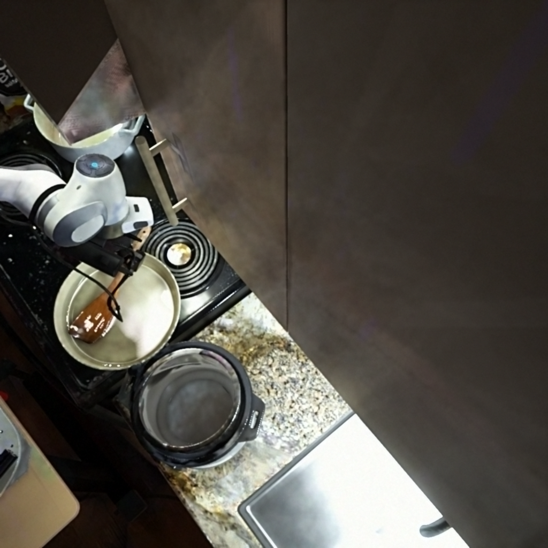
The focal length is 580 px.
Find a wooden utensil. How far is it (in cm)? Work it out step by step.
Location: (85, 337)
Edge pixels: (83, 309), (106, 328)
Size in the image = sqrt((106 - 83)^2 + (328 - 309)^2) = 30 px
Real size: about 7.3 cm
Depth = focal length * real size / size in the image = 580 * 7.3 / 30 = 141.1 cm
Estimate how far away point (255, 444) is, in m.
1.33
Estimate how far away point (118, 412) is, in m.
1.51
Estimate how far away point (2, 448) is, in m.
1.24
